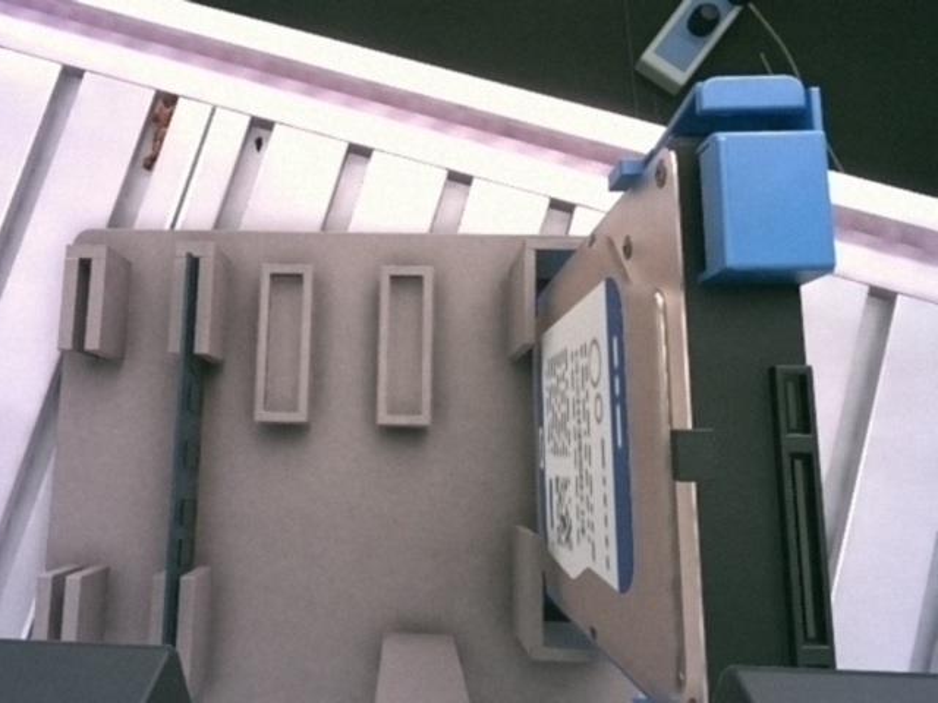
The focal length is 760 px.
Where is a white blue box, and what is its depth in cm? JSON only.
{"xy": [677, 37], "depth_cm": 109.6}
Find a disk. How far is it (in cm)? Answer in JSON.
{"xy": [642, 391], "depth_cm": 14.2}
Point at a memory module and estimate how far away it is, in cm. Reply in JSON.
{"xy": [191, 412], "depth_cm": 26.0}
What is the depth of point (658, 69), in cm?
109.4
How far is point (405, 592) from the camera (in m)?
0.264
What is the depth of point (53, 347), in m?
0.288
